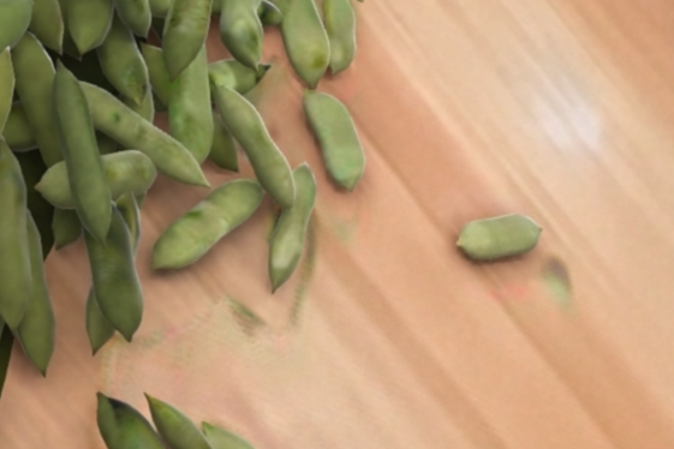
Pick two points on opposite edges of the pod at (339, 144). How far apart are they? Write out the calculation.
Actual span ≈ 3.1 cm
Opposite edges: (318, 91), (355, 183)
Span in the image = √((355 − 318)² + (183 − 91)²) = 99 px
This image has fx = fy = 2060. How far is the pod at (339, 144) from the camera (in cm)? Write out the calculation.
Depth = focal length × actual span ÷ span in the image = 2060 × 3.1 ÷ 99 = 64.5 cm
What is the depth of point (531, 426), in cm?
60.1
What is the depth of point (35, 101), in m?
0.530
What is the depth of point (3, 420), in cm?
51.5
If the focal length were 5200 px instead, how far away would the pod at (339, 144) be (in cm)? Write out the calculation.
Depth = focal length × actual span ÷ span in the image = 5200 × 3.1 ÷ 99 = 162.8 cm
